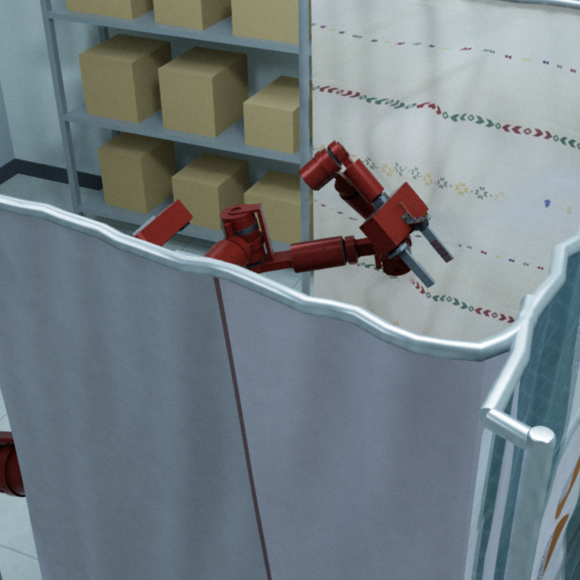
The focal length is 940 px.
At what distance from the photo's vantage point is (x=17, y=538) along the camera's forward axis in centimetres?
287.5

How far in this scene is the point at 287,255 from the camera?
205.0 cm

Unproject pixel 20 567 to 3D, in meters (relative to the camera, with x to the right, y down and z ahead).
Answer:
(-0.789, 0.814, 2.782)

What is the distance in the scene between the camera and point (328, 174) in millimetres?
1838

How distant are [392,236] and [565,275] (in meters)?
0.897

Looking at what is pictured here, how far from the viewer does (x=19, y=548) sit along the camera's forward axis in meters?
2.842

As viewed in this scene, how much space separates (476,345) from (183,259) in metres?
0.306

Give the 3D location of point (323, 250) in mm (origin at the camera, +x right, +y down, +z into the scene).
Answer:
(72, -85, 2011)

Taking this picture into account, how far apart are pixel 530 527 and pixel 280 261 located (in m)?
1.330

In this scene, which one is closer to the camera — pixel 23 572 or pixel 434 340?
pixel 434 340

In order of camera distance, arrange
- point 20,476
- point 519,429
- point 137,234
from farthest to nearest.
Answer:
point 137,234
point 20,476
point 519,429

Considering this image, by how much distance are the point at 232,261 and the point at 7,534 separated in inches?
57.32

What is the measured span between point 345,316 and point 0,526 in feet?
7.780

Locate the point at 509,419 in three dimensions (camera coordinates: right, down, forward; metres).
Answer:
(0.170, 0.101, 0.724)

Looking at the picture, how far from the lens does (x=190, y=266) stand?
0.933 m

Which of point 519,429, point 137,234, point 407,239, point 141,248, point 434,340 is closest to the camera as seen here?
point 519,429

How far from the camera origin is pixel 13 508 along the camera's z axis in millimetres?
2978

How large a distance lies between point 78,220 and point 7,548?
2118 millimetres

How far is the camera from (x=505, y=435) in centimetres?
72.2

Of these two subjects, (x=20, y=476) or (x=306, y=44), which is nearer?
(x=20, y=476)

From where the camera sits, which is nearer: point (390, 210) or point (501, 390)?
point (501, 390)

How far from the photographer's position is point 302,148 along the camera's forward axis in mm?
2152

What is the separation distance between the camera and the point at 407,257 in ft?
5.979
